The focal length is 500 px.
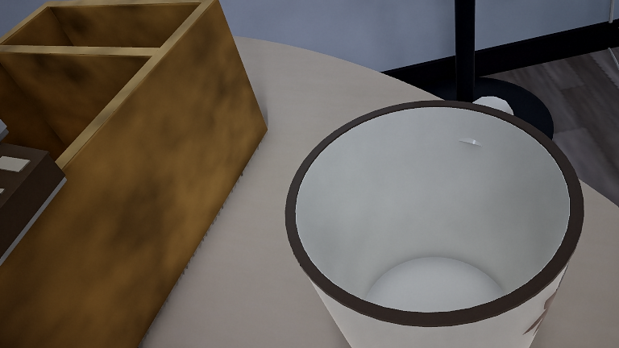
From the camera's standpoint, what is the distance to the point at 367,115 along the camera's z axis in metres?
0.163

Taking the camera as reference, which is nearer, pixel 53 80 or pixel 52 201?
pixel 52 201

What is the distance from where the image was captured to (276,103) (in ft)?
1.056

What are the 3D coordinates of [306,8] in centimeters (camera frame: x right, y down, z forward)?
(-0.7, -42.6, 128.0)

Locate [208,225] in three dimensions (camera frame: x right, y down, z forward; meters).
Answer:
(-0.052, 0.027, 0.258)

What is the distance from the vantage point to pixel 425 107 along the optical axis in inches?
6.31

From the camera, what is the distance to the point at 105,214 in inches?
7.62

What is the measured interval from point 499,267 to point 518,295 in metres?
0.082

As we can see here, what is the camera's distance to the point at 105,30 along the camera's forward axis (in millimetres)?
281

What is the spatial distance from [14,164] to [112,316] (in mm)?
78

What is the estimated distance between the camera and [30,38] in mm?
277

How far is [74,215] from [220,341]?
8.1 cm

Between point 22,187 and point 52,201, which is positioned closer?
point 22,187

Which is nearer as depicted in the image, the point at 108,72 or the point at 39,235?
the point at 39,235

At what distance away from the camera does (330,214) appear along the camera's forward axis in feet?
0.556

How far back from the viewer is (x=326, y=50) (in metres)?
1.370

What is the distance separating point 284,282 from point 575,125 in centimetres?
122.8
